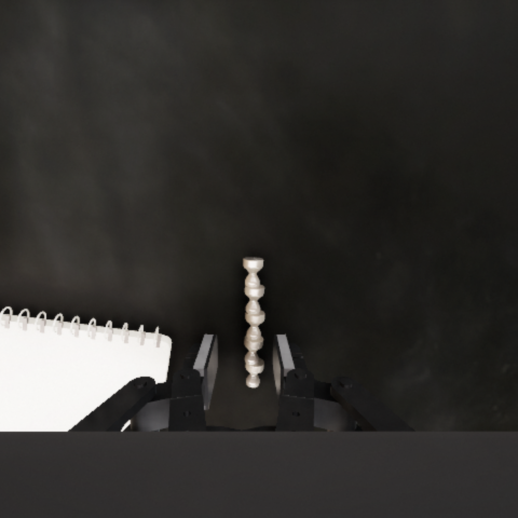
| point (220, 280) alignment move from the tool axis (cm; positive means right and up) | -1.3, 4.1 |
| range to point (505, 381) from gripper tips (cm) | 18.0 |
| L/R of point (210, 131) w.r.t. gripper | left |
